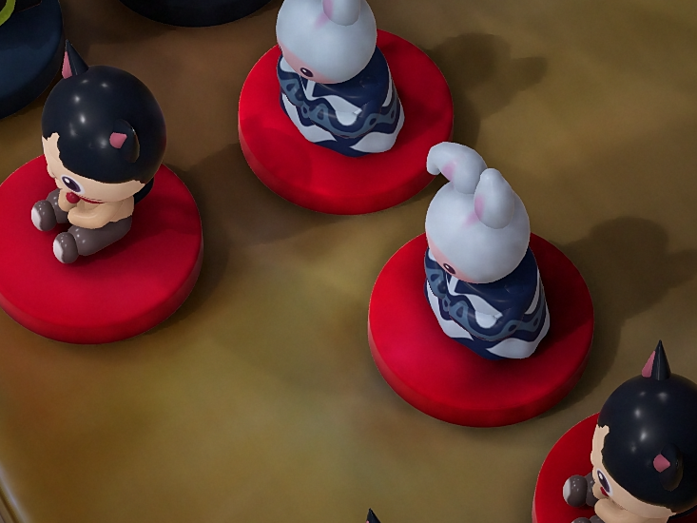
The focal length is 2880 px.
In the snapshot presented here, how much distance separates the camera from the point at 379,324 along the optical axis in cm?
57.4

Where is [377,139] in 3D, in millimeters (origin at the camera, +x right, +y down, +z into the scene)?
(6, -25, 594)

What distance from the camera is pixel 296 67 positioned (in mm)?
581

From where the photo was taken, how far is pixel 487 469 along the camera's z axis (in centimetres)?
56.5

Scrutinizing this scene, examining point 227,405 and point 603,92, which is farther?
point 603,92

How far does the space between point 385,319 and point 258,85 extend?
6.4 centimetres

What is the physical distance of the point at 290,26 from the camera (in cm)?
57.6

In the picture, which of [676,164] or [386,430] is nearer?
[386,430]

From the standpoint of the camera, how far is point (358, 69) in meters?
0.581

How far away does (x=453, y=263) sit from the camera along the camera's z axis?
1.811 feet

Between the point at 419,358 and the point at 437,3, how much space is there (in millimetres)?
97

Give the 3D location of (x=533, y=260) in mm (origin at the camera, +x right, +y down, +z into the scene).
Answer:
(36, 0, 563)

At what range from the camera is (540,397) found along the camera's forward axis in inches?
22.27

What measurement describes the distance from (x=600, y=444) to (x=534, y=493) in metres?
0.036

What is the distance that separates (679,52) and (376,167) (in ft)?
0.249

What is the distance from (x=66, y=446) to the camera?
0.566m
